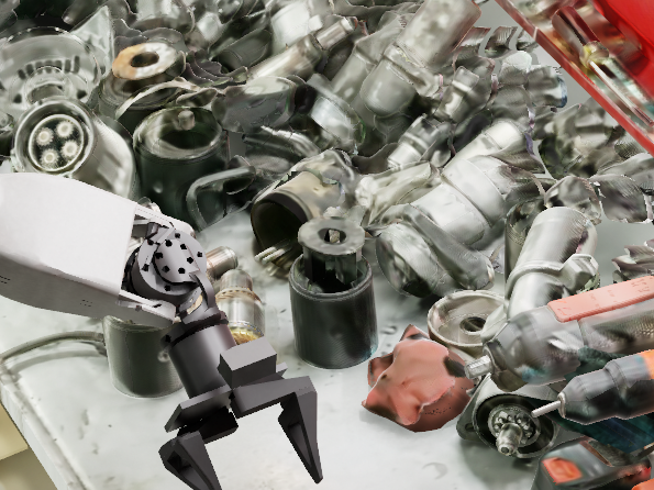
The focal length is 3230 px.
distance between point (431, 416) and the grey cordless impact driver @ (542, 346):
0.25 m
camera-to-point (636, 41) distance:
3.22 m
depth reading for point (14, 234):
2.72 m
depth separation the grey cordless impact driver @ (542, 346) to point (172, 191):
0.48 m
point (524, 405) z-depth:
2.86 m
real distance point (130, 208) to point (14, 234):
0.11 m
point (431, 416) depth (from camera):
2.94 m
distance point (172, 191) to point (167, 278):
0.44 m
